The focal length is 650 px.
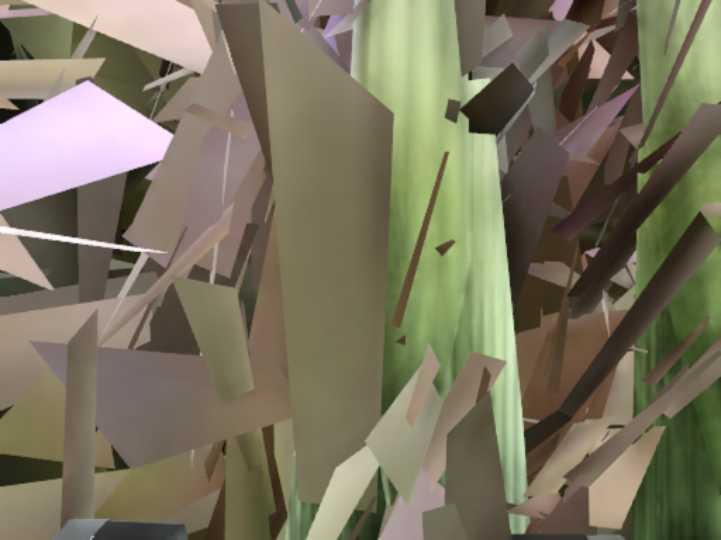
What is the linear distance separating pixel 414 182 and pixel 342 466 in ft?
0.150

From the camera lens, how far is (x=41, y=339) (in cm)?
10.4

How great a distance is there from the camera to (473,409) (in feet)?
0.263

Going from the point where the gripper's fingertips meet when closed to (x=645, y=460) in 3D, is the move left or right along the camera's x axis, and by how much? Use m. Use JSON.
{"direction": "right", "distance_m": 0.045}

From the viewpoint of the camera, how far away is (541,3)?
0.463 ft

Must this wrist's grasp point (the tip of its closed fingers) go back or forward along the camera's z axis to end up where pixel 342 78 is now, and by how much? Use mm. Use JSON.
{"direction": "back", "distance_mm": 18}

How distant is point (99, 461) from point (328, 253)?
0.052 m

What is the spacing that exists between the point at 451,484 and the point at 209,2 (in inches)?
3.32

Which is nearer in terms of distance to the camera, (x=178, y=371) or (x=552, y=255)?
(x=178, y=371)

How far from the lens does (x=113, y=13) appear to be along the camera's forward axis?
107 mm

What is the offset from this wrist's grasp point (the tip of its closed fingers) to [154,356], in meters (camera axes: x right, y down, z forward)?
(-0.026, -0.029, 0.001)

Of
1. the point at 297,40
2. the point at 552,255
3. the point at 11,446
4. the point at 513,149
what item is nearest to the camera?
the point at 297,40

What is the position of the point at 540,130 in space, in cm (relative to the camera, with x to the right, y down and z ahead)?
(2.8, -2.2, 10.3)

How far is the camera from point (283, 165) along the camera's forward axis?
0.233ft

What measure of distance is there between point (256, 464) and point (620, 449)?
0.059 meters

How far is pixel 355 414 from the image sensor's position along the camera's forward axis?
0.308 feet

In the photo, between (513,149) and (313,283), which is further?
(513,149)

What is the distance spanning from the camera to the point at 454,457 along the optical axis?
8.5cm

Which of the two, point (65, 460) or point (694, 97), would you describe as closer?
point (65, 460)

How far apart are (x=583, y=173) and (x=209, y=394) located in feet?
0.456

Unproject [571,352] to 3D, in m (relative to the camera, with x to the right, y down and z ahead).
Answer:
(0.045, 0.018, 0.140)

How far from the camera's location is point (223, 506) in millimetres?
120

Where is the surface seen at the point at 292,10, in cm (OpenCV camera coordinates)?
(-1.1, -4.2, 10.5)

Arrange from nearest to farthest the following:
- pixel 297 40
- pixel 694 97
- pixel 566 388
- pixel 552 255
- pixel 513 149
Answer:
pixel 297 40, pixel 694 97, pixel 566 388, pixel 513 149, pixel 552 255

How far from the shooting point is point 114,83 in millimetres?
157

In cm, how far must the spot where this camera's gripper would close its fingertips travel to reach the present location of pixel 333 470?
1.4
